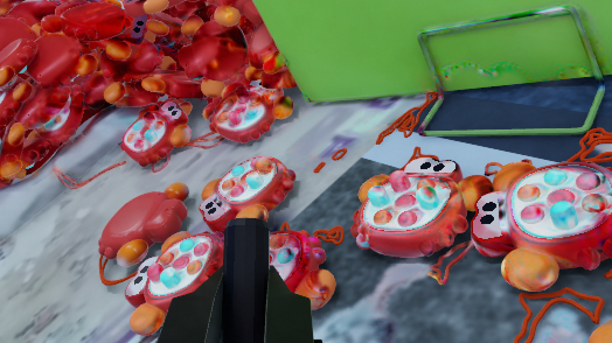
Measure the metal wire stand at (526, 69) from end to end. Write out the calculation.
True span ≈ 15.1 cm
Edge pixels: (429, 71), (598, 69)
Span in the image = sqrt((598 - 429)^2 + (71 - 69)^2) = 169 px
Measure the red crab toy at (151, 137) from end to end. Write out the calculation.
True span ≈ 9.5 cm
Edge pixels: (131, 158), (181, 108)
Span in the image = sqrt((181 - 131)^2 + (158 - 108)^2) = 71 px
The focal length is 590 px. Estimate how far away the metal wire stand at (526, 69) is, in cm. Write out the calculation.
Depth = focal length * true span / span in the image = 590 * 15.1 / 169 = 52.7 cm
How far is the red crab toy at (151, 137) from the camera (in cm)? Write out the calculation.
Depth = focal length * true span / span in the image = 590 * 9.5 / 71 = 78.9 cm
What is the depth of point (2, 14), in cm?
96.0
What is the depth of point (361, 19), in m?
0.605
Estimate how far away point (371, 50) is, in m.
0.624
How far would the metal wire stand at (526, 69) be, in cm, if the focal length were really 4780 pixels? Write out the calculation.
Depth = focal length * true span / span in the image = 4780 * 15.1 / 169 = 427.1 cm
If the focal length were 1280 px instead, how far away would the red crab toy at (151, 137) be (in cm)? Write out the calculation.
Depth = focal length * true span / span in the image = 1280 * 9.5 / 71 = 171.3 cm
